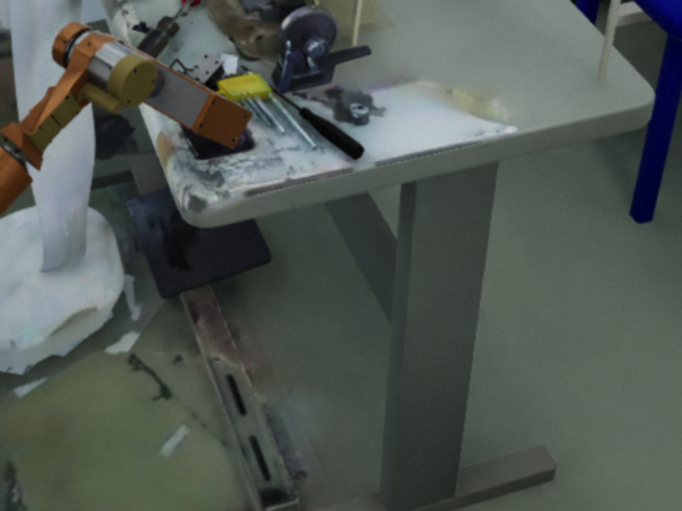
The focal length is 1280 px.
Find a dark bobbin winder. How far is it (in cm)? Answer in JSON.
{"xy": [304, 51], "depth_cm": 147.1}
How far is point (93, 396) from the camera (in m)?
2.148
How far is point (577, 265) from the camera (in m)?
2.342
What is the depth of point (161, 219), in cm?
237.4
